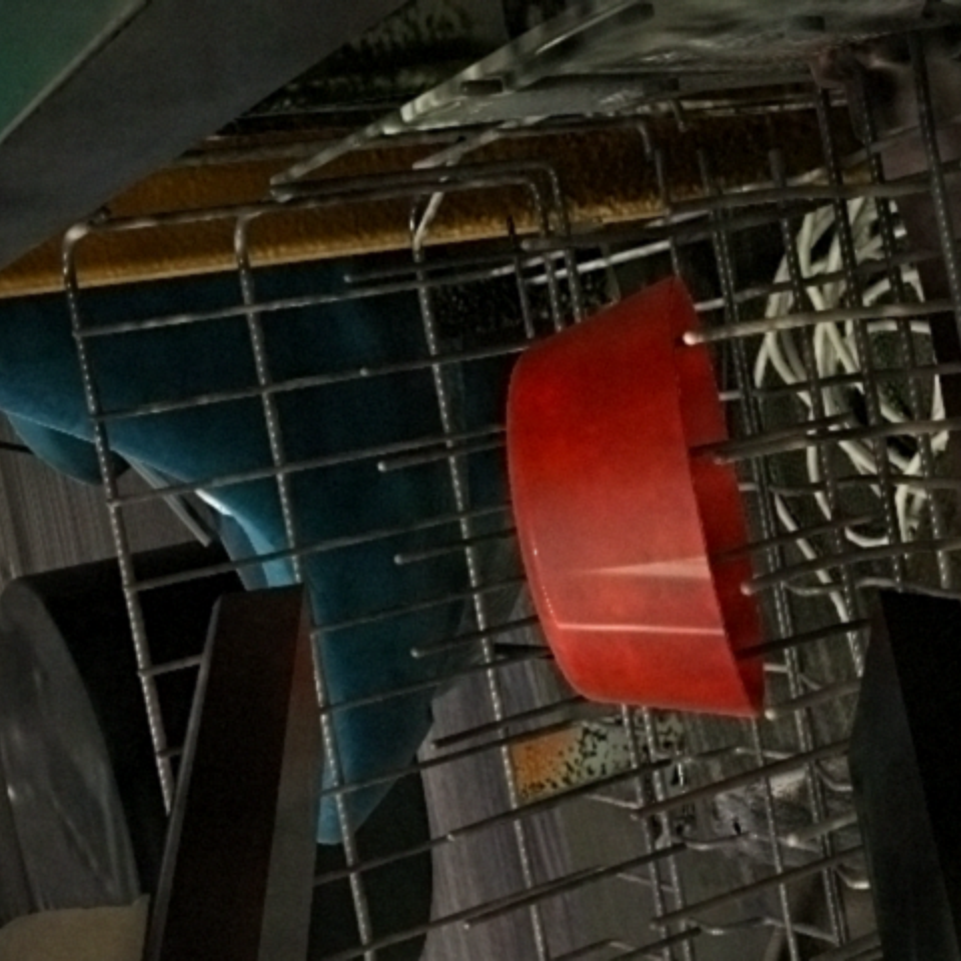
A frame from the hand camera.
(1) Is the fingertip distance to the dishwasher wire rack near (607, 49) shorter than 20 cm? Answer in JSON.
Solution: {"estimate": false}
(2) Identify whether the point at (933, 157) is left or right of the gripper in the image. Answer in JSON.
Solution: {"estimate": "right"}
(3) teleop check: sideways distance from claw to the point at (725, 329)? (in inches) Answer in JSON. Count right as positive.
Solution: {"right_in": 1.6}
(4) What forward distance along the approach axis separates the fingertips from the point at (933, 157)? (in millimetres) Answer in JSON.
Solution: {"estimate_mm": 283}
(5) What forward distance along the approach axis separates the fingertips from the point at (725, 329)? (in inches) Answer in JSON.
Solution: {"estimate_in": 9.0}
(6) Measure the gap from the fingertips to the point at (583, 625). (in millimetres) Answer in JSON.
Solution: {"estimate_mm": 290}
